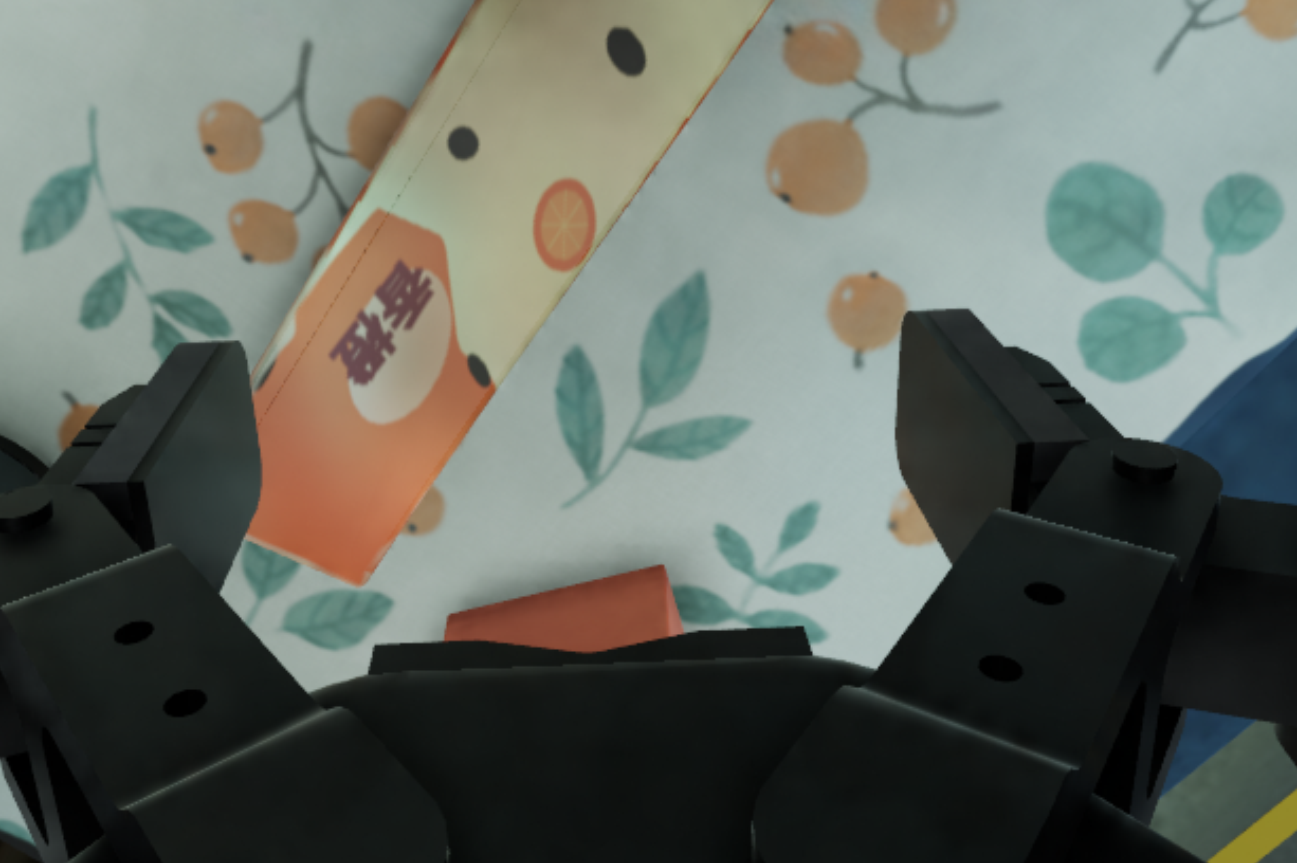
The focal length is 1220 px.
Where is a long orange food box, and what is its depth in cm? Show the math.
Location: (599, 60)
Edges: (442, 57), (638, 188)
Apparent size = √((638 - 442)² + (188 - 57)²) = 236 px
Real size ≈ 4.9 cm
Distance from the camera = focal length × real size / apparent size = 1220 × 4.9 / 236 = 25.3 cm
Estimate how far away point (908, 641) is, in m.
0.074
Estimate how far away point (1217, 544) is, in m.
0.100
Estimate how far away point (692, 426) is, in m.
0.367
